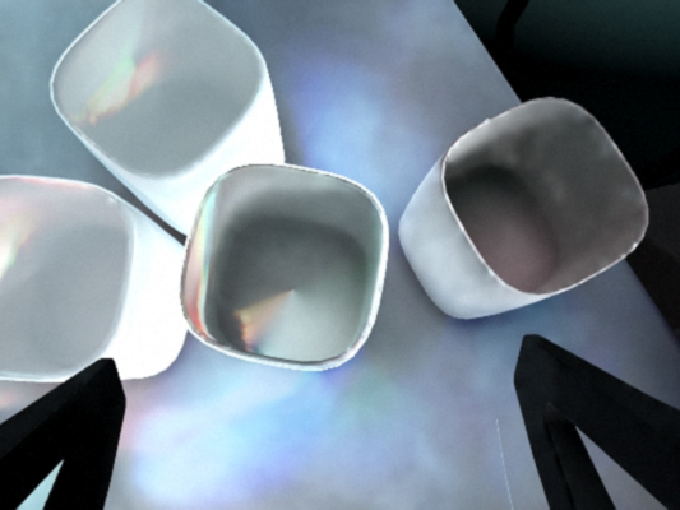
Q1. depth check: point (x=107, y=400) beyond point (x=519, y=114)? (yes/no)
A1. No.

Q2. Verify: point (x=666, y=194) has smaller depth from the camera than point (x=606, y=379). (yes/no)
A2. No.

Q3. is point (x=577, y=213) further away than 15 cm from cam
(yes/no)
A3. Yes.

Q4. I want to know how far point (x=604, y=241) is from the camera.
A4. 22.4 cm.

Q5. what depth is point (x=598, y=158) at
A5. 21.2 cm.

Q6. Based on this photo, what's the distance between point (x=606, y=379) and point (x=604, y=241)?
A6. 15.4 cm.

